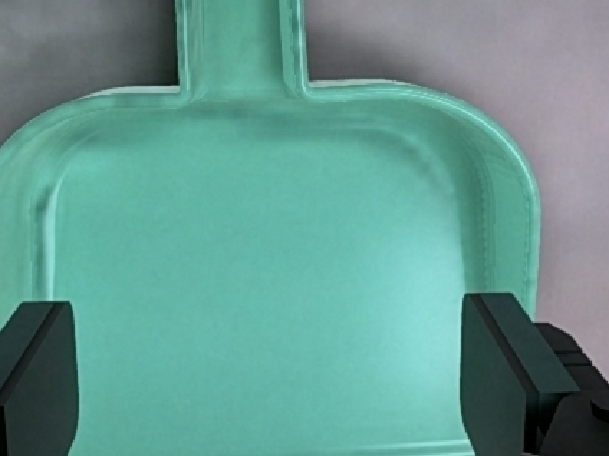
sensor-to-pixel (453, 326) distance (meters) ... 0.274
pixel (9, 250) → pixel (119, 393) length (meters) ... 0.053
pixel (79, 336) depth (from camera) (meters) ... 0.272
depth of pixel (236, 369) (meters) ... 0.276
pixel (9, 250) range from camera (meters) ... 0.251
